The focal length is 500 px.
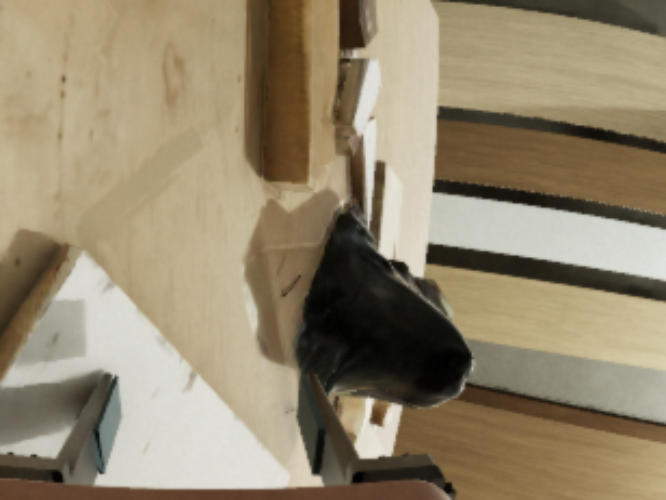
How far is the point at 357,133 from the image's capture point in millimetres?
422

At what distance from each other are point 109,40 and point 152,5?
3.7 cm

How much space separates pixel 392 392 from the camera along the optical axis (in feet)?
1.49

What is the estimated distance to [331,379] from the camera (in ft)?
1.53

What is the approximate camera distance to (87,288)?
0.584ft

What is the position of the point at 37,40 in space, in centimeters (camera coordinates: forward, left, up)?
(16.0, 10.9, 8.5)

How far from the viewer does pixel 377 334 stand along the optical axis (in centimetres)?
42.9

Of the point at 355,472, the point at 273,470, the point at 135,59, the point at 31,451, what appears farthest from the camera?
the point at 273,470

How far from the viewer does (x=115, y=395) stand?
0.18 m

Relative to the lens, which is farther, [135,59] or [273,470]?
[273,470]

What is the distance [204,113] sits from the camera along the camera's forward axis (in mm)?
270

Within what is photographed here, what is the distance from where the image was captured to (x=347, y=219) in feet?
1.56

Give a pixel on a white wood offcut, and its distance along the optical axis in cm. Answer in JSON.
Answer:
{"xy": [351, 124], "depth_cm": 40.8}

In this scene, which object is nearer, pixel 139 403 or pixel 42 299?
pixel 42 299

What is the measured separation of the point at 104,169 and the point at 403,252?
0.61 metres

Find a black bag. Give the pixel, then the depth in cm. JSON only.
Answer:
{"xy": [409, 349], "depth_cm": 41.1}

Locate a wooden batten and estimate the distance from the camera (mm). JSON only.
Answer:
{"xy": [301, 113], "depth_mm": 324}

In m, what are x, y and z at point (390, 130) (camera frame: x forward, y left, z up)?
(0.636, -0.077, 0.151)

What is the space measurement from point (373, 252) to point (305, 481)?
0.871ft

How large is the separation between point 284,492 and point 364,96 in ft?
1.21
